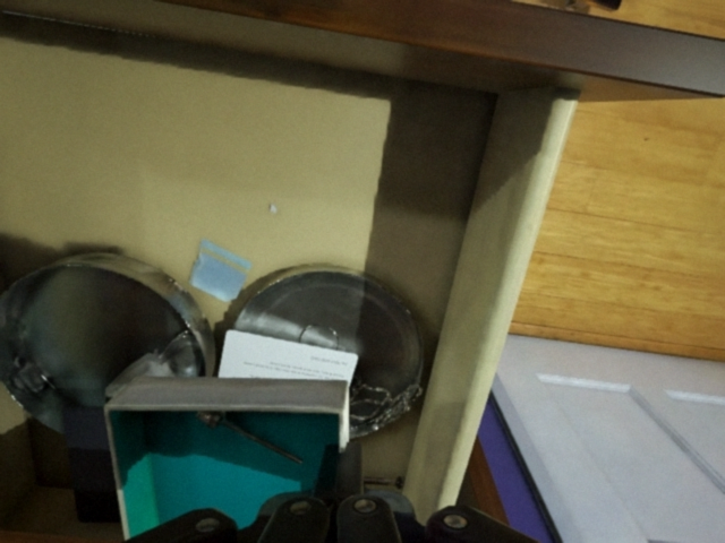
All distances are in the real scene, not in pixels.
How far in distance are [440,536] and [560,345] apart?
1441mm

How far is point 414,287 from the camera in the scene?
0.889ft

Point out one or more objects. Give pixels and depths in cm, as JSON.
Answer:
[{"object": "jewelry", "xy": [411, 402], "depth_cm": 28.4}, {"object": "metal pin", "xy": [209, 415], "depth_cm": 13.4}]

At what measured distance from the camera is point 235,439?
14.3 centimetres

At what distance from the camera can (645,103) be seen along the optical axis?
115.1 centimetres

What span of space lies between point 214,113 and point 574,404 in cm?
115.0

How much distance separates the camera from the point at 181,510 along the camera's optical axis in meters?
0.15

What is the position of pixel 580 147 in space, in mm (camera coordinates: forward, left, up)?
(1191, -616, 350)

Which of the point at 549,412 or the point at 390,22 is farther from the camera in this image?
the point at 549,412

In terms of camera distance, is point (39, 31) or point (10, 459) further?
point (10, 459)

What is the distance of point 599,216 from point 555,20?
1.32 meters

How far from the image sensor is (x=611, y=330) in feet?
4.61

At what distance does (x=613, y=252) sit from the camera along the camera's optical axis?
130.5 centimetres

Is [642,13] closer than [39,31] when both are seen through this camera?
No

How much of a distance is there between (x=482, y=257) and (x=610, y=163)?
48.10 inches

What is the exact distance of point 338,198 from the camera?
250 mm

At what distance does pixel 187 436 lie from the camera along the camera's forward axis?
14.3cm

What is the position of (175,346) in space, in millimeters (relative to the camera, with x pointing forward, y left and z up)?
(275, 122, -49)
